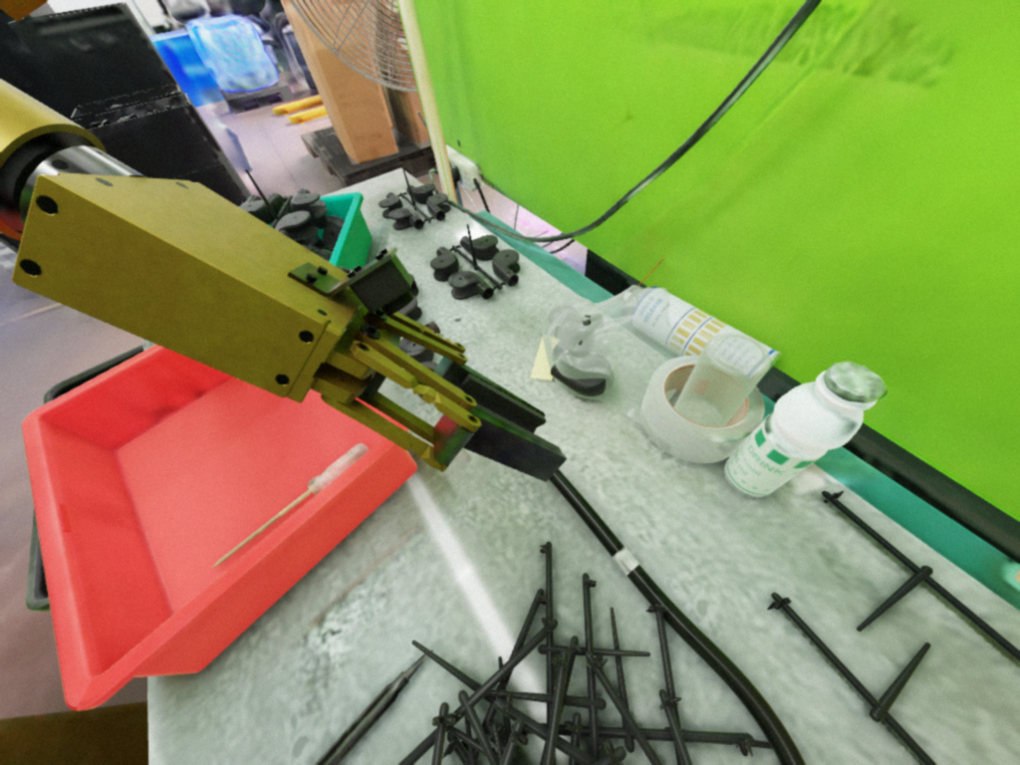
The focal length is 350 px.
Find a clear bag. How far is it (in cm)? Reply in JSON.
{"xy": [583, 343], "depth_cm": 41.2}
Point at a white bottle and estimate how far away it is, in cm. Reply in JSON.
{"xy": [765, 465], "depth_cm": 29.3}
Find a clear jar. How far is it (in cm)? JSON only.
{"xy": [733, 372], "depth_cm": 29.4}
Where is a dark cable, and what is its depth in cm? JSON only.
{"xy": [790, 28], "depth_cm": 23.6}
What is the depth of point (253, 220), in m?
0.18
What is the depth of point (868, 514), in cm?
31.8
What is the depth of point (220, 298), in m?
0.13
